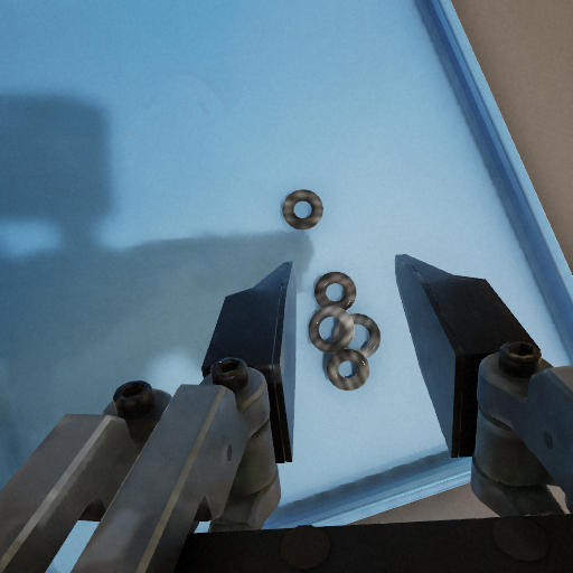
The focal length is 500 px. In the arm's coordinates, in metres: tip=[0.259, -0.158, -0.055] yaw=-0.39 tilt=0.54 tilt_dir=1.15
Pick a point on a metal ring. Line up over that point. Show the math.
Metal ring: at (290, 221)
Where the gripper would land: (338, 285)
Offset right in the image: about -0.016 m
Offset up in the image: about 0.024 m
Image right, in the arm's axes = (cos(yaw), sin(yaw)) = (cos(-0.39), sin(-0.39)) = (0.925, -0.380)
Image up, in the arm's axes = (-sin(yaw), cos(yaw)) = (0.380, 0.925)
Move = offset right * image right + offset up * image up = -0.016 * (0.925, -0.380) + 0.024 * (0.380, 0.925) = (-0.006, 0.028) m
Goal = tip + move = (0.259, -0.158) + (-0.006, 0.028) = (0.253, -0.130) m
Length of the move = sqrt((-0.006)^2 + 0.028^2) = 0.029 m
Lined up before the move (within 0.02 m)? 0.029 >= 0.02, so no
